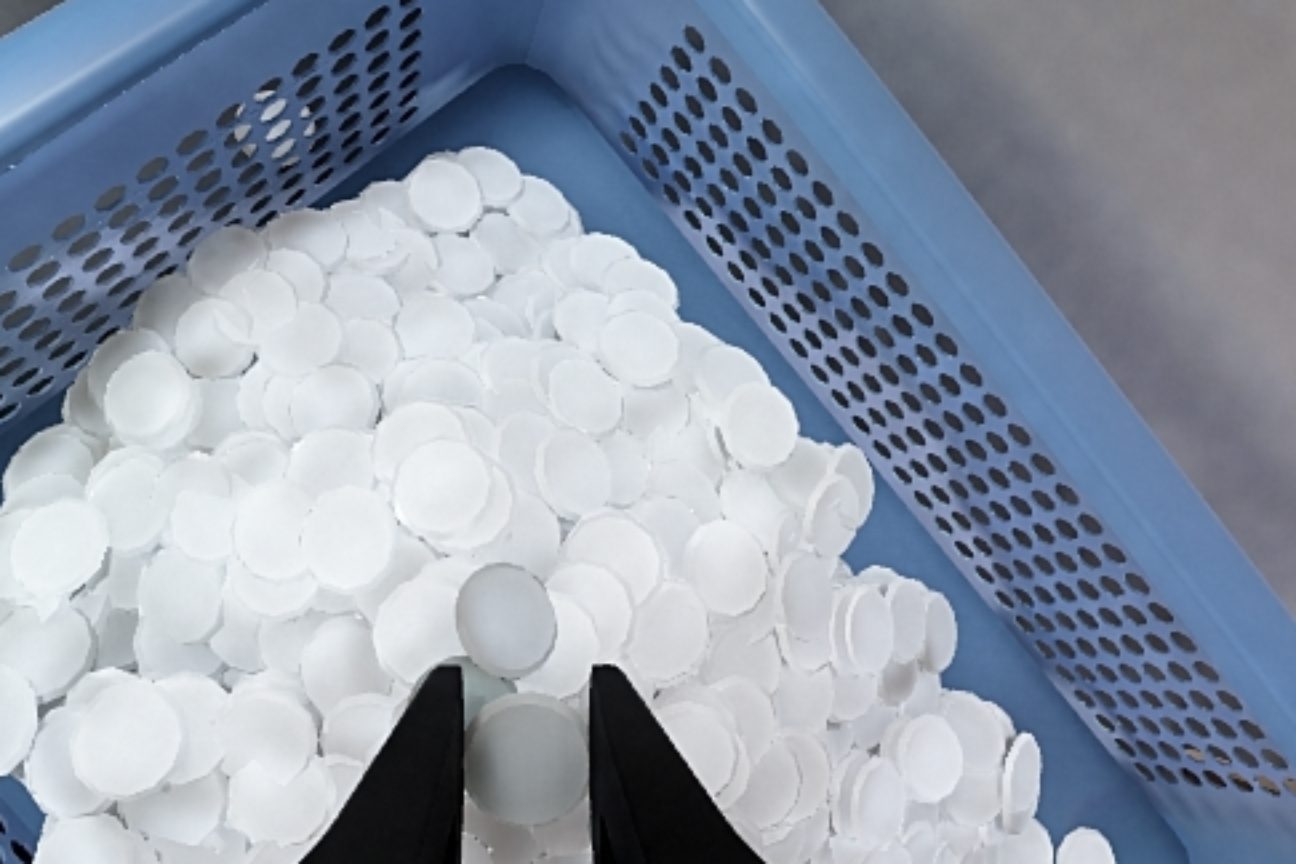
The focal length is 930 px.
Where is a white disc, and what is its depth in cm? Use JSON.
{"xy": [516, 740], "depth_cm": 10.6}
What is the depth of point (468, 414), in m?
0.15
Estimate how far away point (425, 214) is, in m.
0.18
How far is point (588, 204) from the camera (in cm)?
20.0
